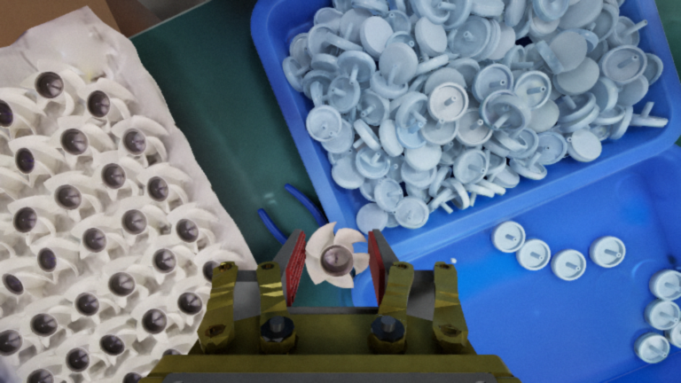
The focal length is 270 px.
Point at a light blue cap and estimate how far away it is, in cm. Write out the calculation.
Pixel: (669, 290)
Endpoints: (665, 269), (665, 300)
Size in pixels = 300 - 269 = 31 px
Real size ~ 3.2 cm
Depth = focal length * real size / size in pixels = 270 * 3.2 / 31 = 27.9 cm
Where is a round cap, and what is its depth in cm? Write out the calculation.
Pixel: (508, 240)
Endpoints: (491, 236), (524, 236)
Size in pixels = 524 - 491 = 33 px
Real size ~ 3.3 cm
Depth = focal length * real size / size in pixels = 270 * 3.3 / 33 = 27.0 cm
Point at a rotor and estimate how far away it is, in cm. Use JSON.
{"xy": [327, 254], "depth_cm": 19.3}
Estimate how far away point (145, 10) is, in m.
0.861
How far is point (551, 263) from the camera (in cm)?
27.7
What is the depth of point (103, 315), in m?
0.265
